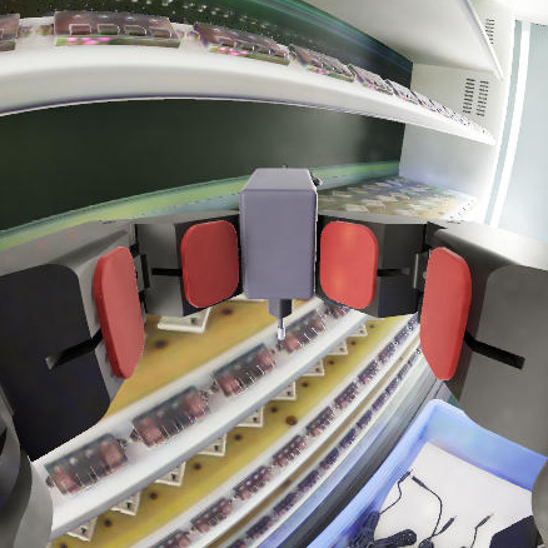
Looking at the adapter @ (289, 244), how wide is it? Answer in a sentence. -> For the adapter @ (289, 244), the width is 3.2 cm.
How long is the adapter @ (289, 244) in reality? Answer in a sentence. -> Lengthwise, the adapter @ (289, 244) comes in at around 9.3 cm.
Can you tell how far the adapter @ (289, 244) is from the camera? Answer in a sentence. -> The adapter @ (289, 244) is at a depth of 13.5 cm.
